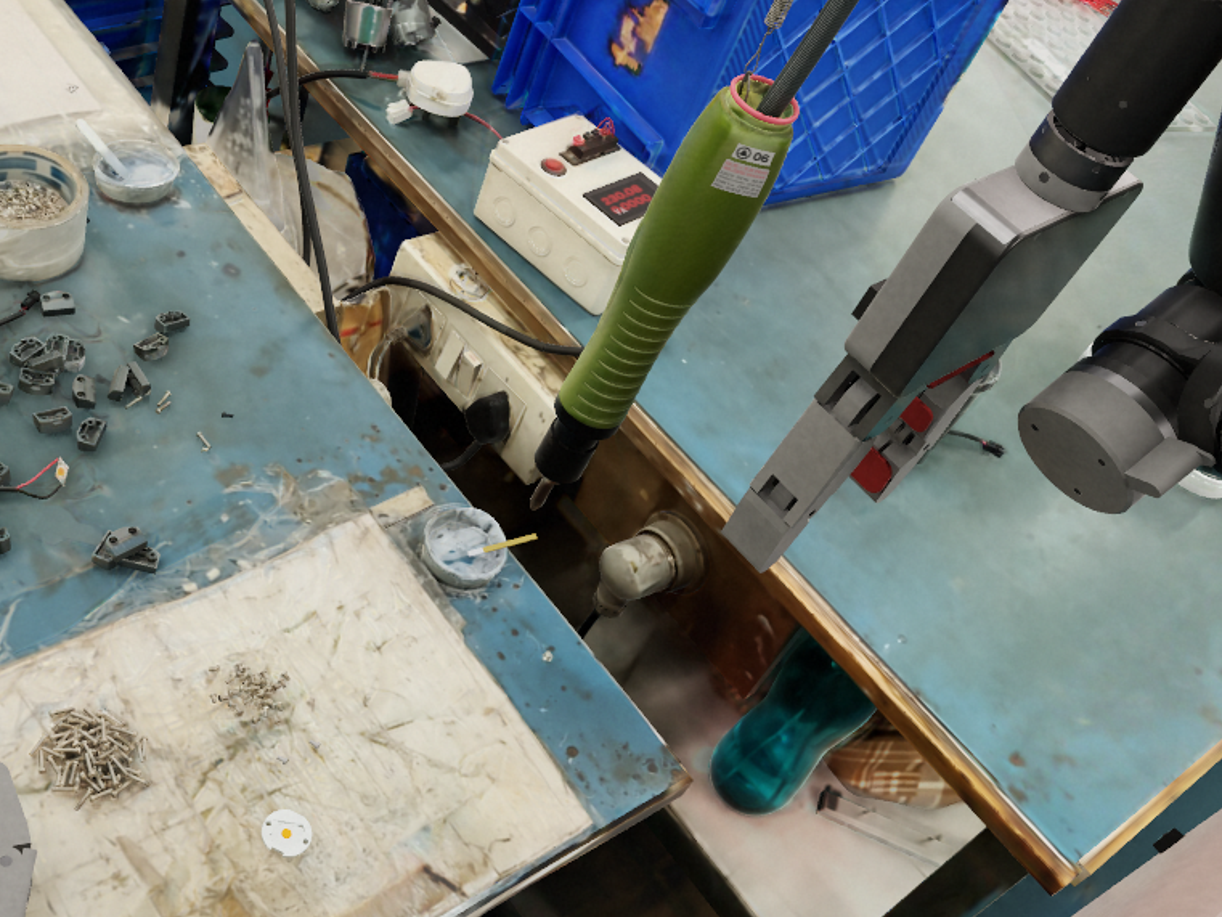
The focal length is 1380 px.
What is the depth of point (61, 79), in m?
1.177
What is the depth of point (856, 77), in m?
1.302
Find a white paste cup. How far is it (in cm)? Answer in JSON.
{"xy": [456, 522], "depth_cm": 96.3}
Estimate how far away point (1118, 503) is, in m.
0.713
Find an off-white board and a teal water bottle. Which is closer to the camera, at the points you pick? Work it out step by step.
Off-white board: pixel (453, 813), depth ≈ 82.1 cm
Teal water bottle: pixel (739, 773), depth ≈ 127.5 cm
Depths: 82.1 < 127.5
Closer to the camera: off-white board
